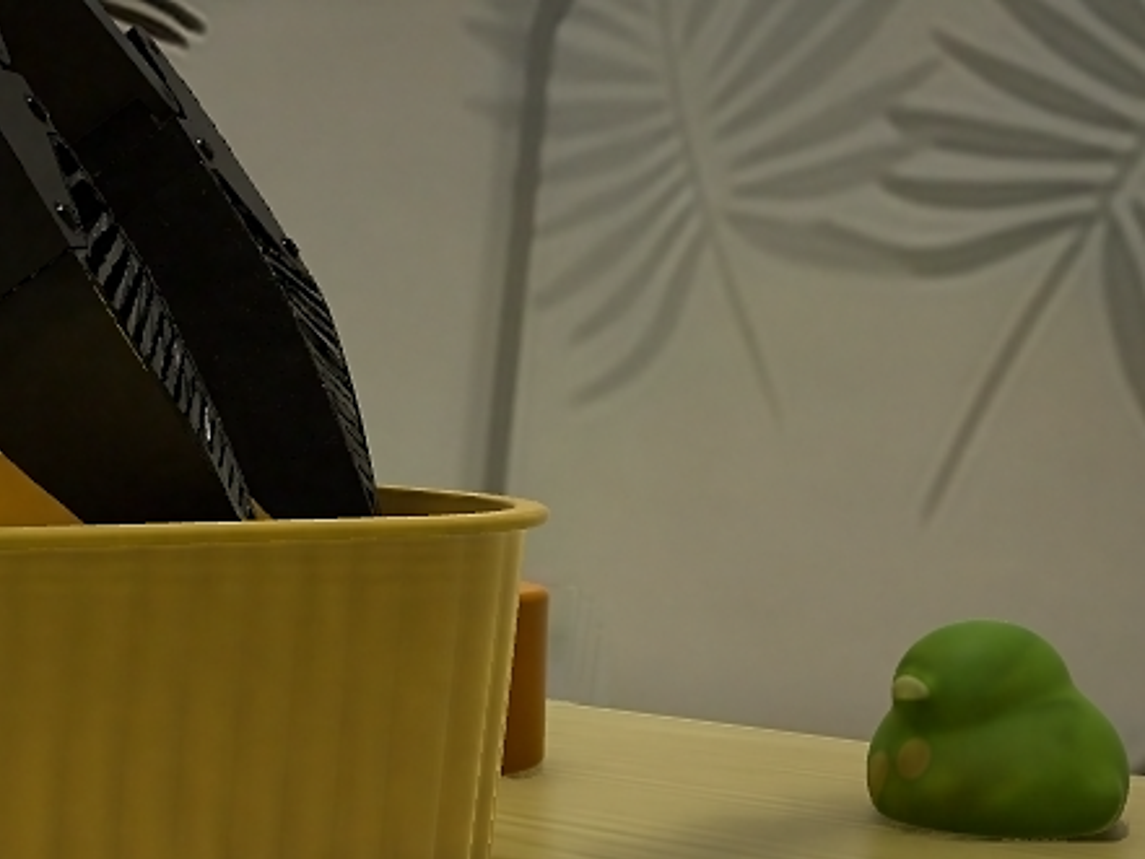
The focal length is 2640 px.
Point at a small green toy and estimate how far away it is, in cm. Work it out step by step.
Pixel: (1019, 738)
Edges: (878, 729), (1113, 729)
Size in pixels = 1113 - 878 = 235 px
Actual size ≈ 4.2 cm
Distance = focal length · actual size / size in pixels = 2640 · 4.2 / 235 = 47.2 cm
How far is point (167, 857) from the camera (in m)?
0.350
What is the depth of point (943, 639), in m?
0.478
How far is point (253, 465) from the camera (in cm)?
43.3
